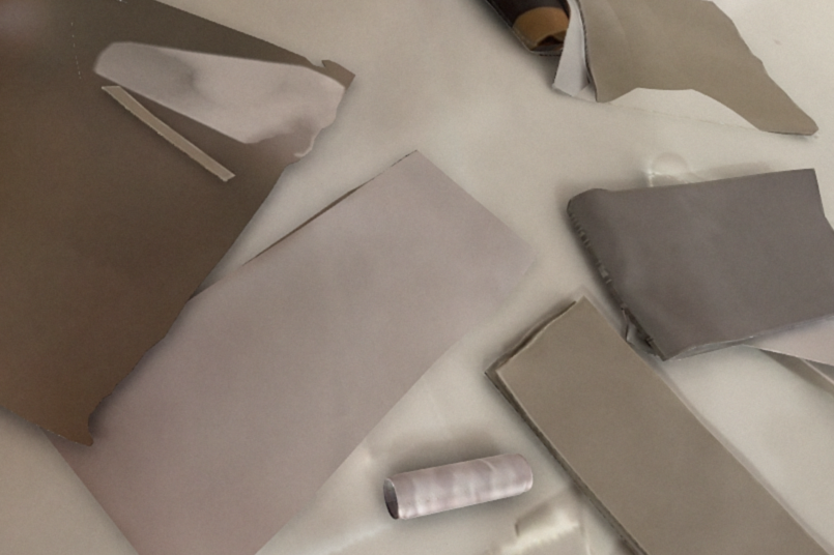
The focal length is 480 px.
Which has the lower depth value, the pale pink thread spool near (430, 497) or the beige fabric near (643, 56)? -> The pale pink thread spool.
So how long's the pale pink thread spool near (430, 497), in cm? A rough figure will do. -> Around 6 centimeters.
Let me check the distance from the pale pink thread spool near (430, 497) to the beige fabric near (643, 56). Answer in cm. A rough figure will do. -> Around 39 centimeters.
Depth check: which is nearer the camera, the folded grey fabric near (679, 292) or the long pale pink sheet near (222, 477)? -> The long pale pink sheet.
